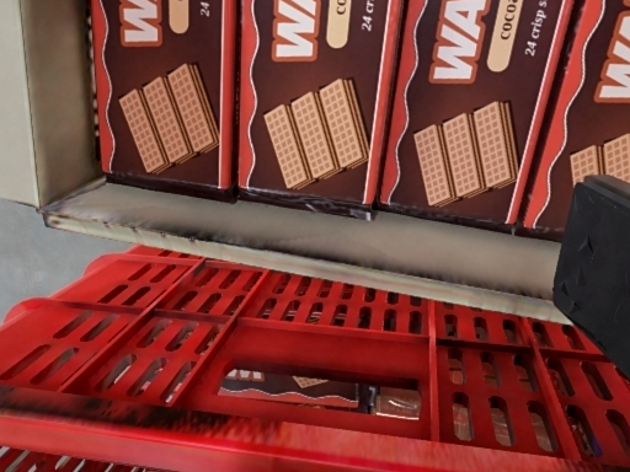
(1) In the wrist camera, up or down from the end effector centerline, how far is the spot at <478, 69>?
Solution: 1.2 cm up.
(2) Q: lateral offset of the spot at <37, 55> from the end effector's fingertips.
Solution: 11.9 cm to the left.
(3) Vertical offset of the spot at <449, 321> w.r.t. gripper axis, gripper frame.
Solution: 12.0 cm down.
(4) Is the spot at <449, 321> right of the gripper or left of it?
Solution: Right.
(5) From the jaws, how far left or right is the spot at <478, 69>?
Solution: 11.5 cm to the right.
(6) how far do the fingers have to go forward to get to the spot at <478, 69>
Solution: 23.8 cm.
